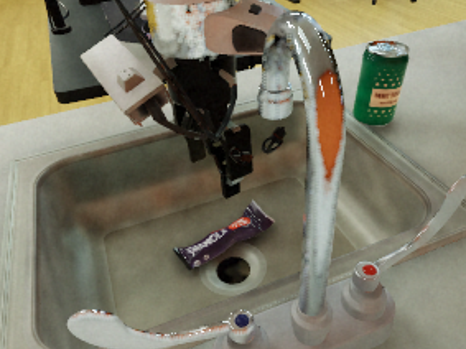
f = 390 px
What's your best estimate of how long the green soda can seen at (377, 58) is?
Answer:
Around 11.1 centimetres.
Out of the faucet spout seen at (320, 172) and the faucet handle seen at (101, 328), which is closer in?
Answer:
The faucet spout.
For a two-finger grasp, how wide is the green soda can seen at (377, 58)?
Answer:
Around 5.6 centimetres.
